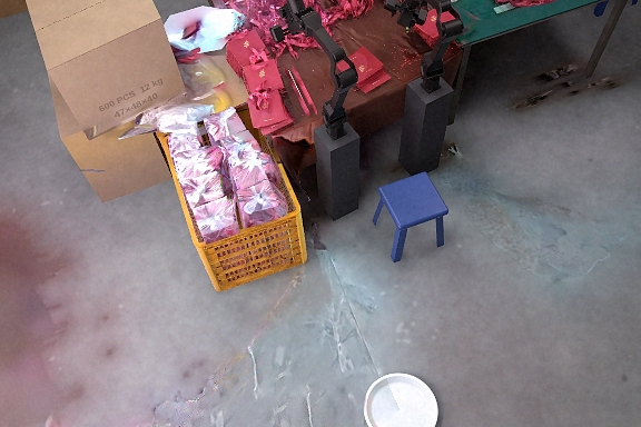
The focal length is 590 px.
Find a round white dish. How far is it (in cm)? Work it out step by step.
Position in the image: (387, 414)
Endpoints: (364, 409), (438, 409)
Apparent span = 438 - 364 = 74 px
Real span ≈ 29.0 cm
Distance from the camera = focal length * real span / apparent span = 590 * 29.0 / 74 = 231.2 cm
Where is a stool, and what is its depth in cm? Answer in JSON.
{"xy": [410, 200], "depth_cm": 249.9}
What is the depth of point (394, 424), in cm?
233.2
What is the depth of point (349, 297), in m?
2.619
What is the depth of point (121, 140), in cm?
270.1
